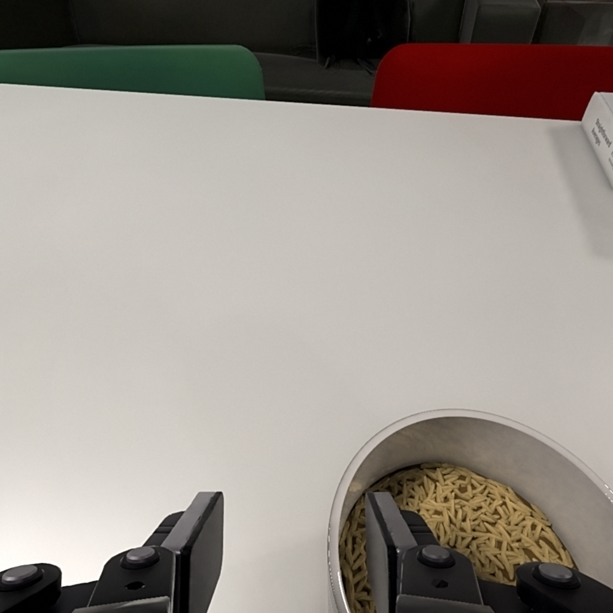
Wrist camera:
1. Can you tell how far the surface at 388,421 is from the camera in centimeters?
24.6 centimetres
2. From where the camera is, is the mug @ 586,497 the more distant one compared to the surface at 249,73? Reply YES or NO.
NO
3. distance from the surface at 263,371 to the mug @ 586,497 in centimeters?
18.0 centimetres
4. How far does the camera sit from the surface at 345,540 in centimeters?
15.0 centimetres
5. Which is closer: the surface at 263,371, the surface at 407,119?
the surface at 263,371
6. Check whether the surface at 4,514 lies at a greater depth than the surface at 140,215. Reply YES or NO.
NO
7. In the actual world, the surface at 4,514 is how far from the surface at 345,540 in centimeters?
17.9 centimetres
